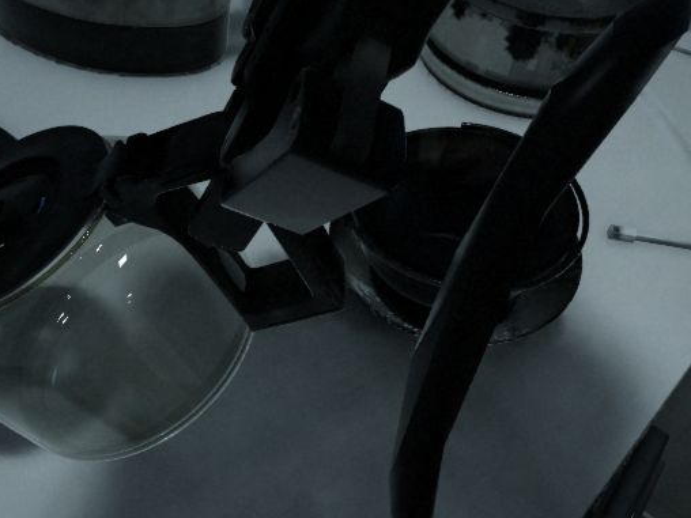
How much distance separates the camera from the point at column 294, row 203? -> 19.2 centimetres
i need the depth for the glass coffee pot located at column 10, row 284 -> 24.0 centimetres
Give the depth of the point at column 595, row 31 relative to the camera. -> 46.6 centimetres
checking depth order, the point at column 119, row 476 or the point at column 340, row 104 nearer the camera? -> the point at column 340, row 104
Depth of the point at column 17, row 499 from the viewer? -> 30.3 centimetres
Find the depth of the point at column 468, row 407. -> 35.3 centimetres
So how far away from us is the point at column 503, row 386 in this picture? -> 36.2 centimetres
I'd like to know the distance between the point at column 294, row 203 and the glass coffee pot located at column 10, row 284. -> 11.1 centimetres
